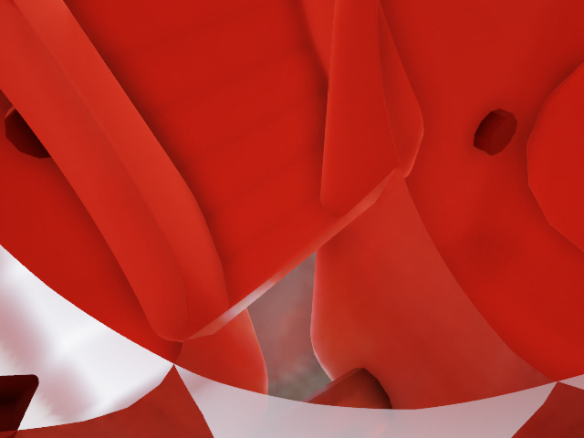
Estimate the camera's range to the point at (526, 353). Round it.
4 centimetres, roughly.
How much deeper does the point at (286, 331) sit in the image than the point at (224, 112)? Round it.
I'd say 4 centimetres.
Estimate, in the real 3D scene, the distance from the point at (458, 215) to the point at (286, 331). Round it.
About 4 centimetres apart.
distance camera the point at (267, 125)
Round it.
Roughly 3 centimetres.
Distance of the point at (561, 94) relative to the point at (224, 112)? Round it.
About 3 centimetres.
